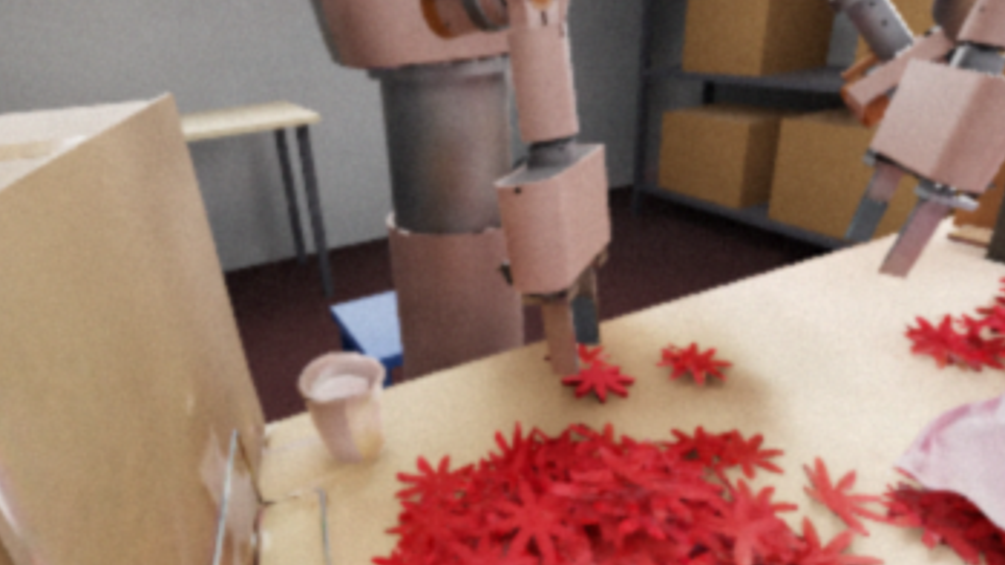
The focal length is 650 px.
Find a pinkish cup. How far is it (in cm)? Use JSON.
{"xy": [344, 436], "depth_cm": 51.3}
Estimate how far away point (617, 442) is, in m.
0.527
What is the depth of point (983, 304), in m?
0.691
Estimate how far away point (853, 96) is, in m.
0.772
